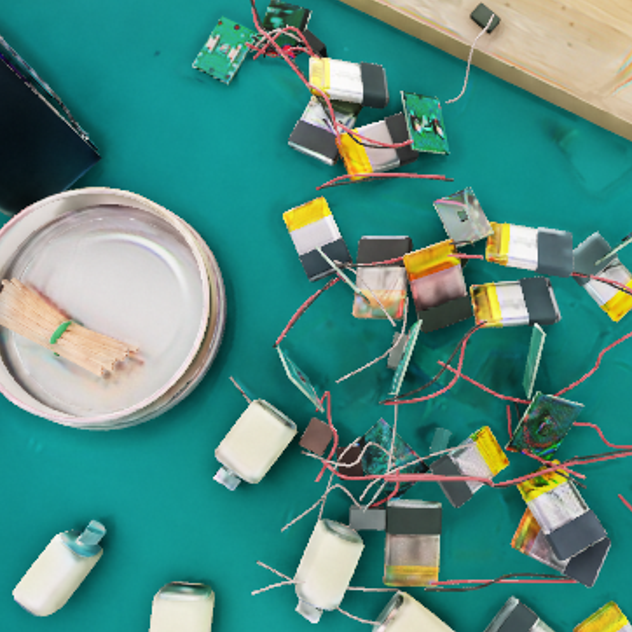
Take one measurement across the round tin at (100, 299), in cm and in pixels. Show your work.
Physical size ~ 8.9 cm
Endpoints: (42, 417), (150, 200)
Size in the image = sqrt((150 - 42)**2 + (417 - 200)**2) = 242 px
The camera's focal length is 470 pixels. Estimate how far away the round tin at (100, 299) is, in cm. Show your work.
Distance from the camera = focal length * physical size / size in the image = 470 * 8.9 / 242 = 17.3 cm
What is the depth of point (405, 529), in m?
0.175
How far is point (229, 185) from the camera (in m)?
0.194
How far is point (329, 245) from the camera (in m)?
0.187
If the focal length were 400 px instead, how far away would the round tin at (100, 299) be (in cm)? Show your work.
Distance from the camera = focal length * physical size / size in the image = 400 * 8.9 / 242 = 14.7 cm
